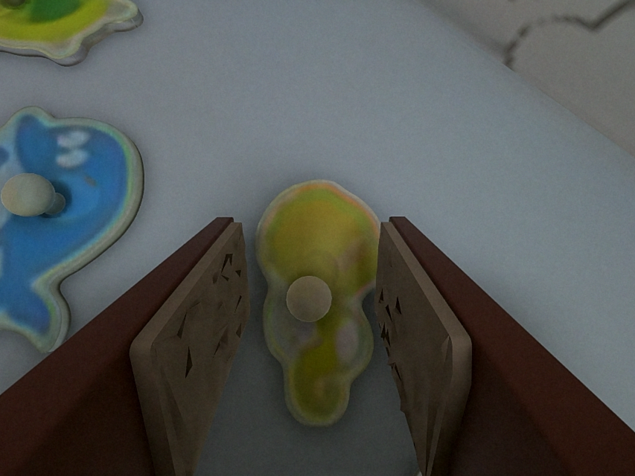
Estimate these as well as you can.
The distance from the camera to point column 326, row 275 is 9.6 centimeters.
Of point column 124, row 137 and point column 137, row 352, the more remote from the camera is point column 124, row 137.
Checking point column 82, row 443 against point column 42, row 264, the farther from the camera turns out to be point column 42, row 264.
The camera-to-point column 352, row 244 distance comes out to 9.8 centimeters.
